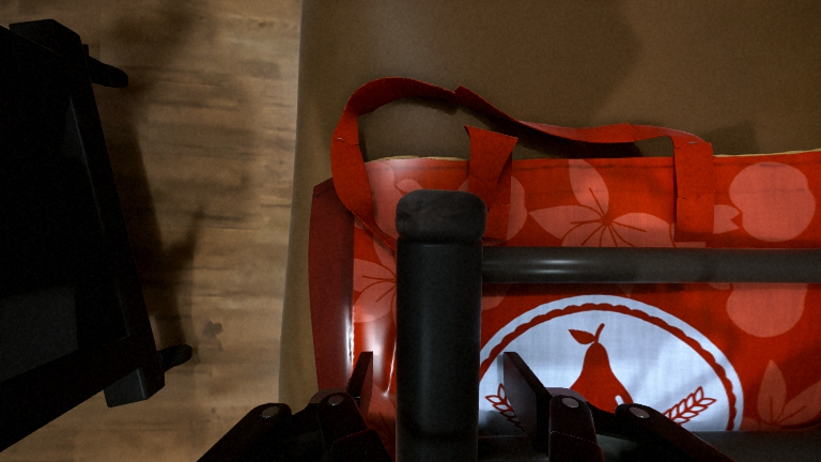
What's the left-right, up-down, front-back correction to get the jaws on pixel (x=320, y=55)? In inches, please. Reply in plain English. Go 2.9 inches to the left, 7.2 inches up and 1.9 inches forward.
Which vertical adjustment, up or down in the camera picture, aims the jaws straight at pixel (x=522, y=199)? Reply in plain English. Camera frame says up.
How far away along the pointing direction is pixel (x=522, y=199) from the gripper fingertips? In inches, please. Reply in plain English. I'd say 0.6 inches.
